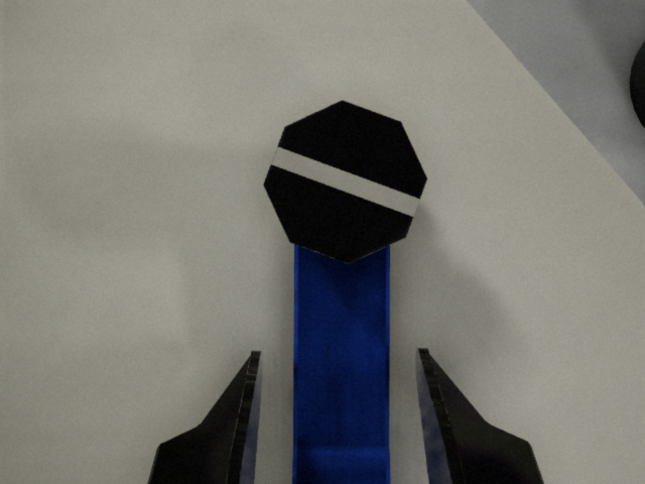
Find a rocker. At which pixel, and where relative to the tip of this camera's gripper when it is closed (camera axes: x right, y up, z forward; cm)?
[353,166], offset (0.2, 3.4, -2.8)

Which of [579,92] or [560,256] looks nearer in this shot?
[560,256]

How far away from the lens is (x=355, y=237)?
116 millimetres

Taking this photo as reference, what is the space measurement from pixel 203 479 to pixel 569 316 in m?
0.091

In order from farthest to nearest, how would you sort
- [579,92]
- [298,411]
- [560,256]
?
[579,92], [560,256], [298,411]

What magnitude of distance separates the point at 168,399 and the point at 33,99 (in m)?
0.073

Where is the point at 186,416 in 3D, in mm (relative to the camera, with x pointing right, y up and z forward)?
(-29, -37, 156)

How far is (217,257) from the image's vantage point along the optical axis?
0.160 meters

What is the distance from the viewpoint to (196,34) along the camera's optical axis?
16.6 cm

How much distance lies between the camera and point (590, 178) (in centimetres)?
16.2

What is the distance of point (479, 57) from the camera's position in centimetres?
16.5

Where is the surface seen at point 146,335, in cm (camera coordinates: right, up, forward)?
(-3.8, -2.0, 15.8)

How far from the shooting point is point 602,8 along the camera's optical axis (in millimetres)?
643

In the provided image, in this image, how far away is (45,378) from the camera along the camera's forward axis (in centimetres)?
15.7

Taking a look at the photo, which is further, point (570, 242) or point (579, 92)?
point (579, 92)

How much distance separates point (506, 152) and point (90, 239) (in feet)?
0.305

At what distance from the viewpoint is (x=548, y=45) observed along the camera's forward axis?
63.9 cm

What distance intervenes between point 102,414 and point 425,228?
0.080m
